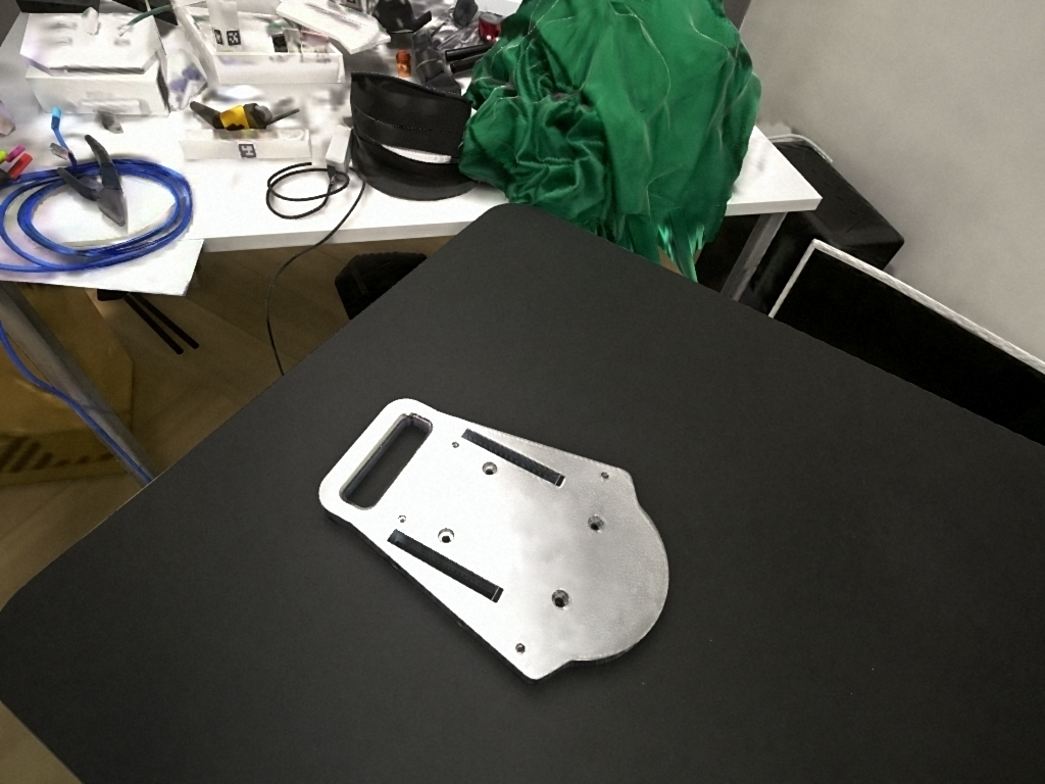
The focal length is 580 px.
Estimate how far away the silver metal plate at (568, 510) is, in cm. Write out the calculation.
Actual size ≈ 28.3 cm
Edges: (380, 413), (644, 635)
Size in pixels = √((644 - 380)² + (635 - 413)²) = 345 px
Distance from the camera = focal length · actual size / size in pixels = 580 · 28.3 / 345 = 47.6 cm
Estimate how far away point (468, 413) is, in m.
0.551
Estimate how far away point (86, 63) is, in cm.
78.6
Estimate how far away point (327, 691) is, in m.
0.396
